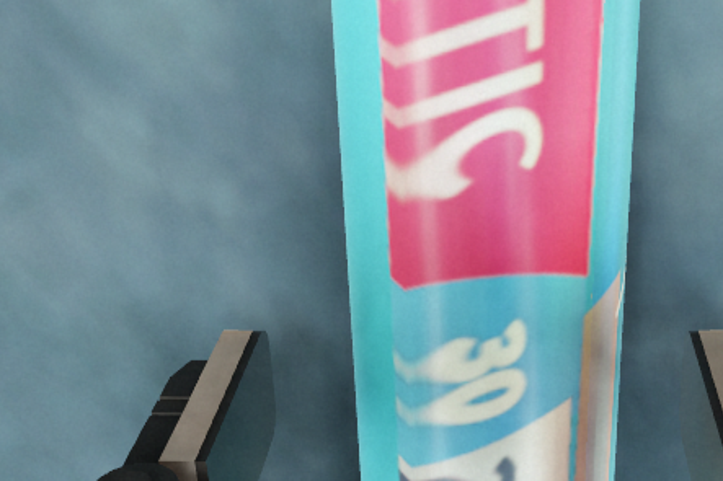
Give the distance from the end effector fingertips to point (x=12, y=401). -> The gap is 0.101 m.
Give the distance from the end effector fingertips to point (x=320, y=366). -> The gap is 0.041 m.
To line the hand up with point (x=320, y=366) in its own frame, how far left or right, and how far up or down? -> Move the gripper 0.032 m to the left and 0.013 m down.
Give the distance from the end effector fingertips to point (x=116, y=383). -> The gap is 0.079 m.
